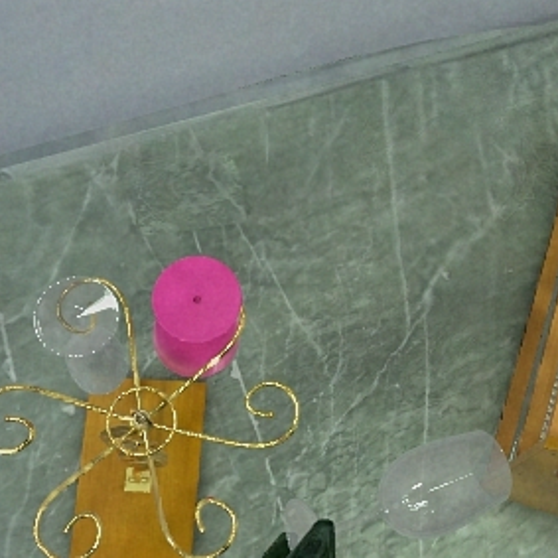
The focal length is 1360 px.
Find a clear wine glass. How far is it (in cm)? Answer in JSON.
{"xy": [462, 464], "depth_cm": 106.5}
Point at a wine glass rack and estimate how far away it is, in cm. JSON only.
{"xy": [158, 432], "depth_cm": 142.5}
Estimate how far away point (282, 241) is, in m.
1.541
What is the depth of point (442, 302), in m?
1.553
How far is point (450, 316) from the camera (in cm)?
154.9
